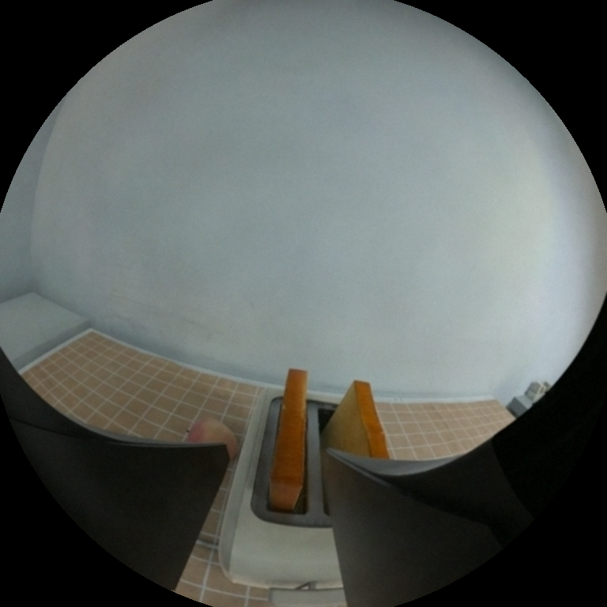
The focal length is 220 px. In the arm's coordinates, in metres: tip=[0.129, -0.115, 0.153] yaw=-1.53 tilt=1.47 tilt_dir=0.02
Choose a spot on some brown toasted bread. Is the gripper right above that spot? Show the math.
Brown toasted bread: at (285, 472)
Spot straight below the gripper: (263, 509)
Offset right in the picture ≈ 0.009 m
Offset up in the picture ≈ 0.009 m
Picture right, in the arm's axes = (cos(yaw), sin(yaw)) = (cos(-1.53), sin(-1.53)) = (0.041, -0.999)
Picture up, in the arm's axes = (-sin(yaw), cos(yaw)) = (0.999, 0.041)
Move = offset right × picture right + offset up × picture up = 0.009 × (0.041, -0.999) + 0.009 × (0.999, 0.041) = (0.009, -0.009) m
Goal = tip + move = (0.129, -0.115) + (0.009, -0.009) = (0.138, -0.124) m
Length of the move = √(0.009² + (-0.009)²) = 0.013 m
Lined up (within 0.02 m)? 0.013 < 0.02, so yes
